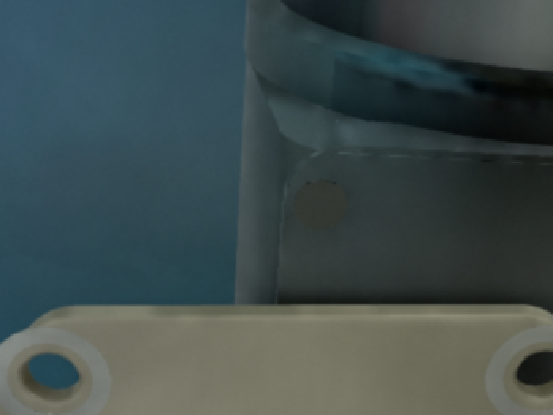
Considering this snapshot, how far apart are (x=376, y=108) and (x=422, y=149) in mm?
13

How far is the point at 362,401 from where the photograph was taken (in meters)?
0.102

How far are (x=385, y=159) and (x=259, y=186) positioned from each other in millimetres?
30

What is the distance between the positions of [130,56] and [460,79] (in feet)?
0.570

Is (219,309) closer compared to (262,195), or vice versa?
(219,309)

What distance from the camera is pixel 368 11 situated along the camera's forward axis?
0.126 m

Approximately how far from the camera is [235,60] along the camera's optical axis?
270 millimetres

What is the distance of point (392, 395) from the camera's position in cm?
10.1

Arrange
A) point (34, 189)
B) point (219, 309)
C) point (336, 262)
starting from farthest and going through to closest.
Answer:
point (34, 189) → point (336, 262) → point (219, 309)

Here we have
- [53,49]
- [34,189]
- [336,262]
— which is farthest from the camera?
[34,189]

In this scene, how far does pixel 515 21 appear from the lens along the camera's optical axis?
11.7cm

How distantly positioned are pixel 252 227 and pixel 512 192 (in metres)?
0.046

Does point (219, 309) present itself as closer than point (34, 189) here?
Yes

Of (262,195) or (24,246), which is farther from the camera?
(24,246)

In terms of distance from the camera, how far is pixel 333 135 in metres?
0.119

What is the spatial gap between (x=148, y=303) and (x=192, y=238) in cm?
3.0

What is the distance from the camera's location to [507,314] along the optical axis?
9.7 cm

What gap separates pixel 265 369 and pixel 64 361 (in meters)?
0.240

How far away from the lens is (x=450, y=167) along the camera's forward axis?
11.6 centimetres

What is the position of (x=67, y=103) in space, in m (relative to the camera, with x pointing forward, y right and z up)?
(0.285, -0.064, 0.032)

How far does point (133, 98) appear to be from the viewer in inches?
11.06

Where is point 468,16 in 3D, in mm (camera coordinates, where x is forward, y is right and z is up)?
(119, 25, 25)

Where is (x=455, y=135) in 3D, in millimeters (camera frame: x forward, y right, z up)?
(121, 24, 10)
